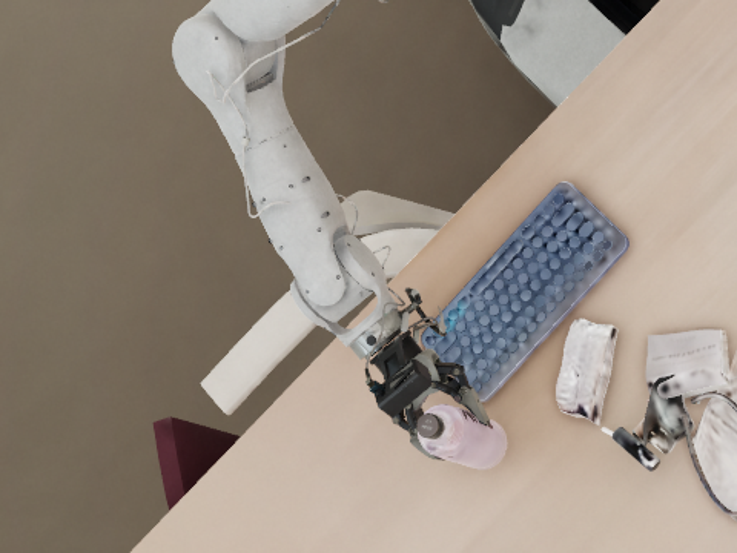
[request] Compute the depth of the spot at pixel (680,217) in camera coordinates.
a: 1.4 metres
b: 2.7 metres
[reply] b
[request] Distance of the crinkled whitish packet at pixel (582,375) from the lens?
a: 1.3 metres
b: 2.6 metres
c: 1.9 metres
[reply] b
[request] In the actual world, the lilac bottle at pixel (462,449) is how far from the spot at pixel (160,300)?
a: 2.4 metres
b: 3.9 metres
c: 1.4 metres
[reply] c
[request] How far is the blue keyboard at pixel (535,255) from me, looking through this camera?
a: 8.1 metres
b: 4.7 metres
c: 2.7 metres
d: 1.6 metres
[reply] c
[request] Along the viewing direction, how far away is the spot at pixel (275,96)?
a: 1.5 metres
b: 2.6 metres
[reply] b
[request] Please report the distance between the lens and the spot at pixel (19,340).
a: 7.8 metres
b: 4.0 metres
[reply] b
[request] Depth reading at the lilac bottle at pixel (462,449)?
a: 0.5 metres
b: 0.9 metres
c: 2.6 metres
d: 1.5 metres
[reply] c
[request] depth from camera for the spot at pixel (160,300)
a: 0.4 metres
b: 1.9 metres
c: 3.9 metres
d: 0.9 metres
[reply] c
